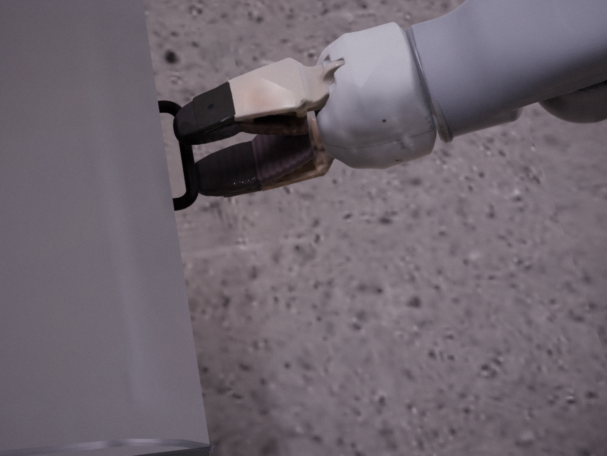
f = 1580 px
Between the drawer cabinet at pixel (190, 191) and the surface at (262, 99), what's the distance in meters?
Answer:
0.08 m
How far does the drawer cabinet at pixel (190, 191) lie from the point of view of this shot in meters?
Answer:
1.04 m
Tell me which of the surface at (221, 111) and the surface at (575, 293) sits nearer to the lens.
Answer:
the surface at (221, 111)
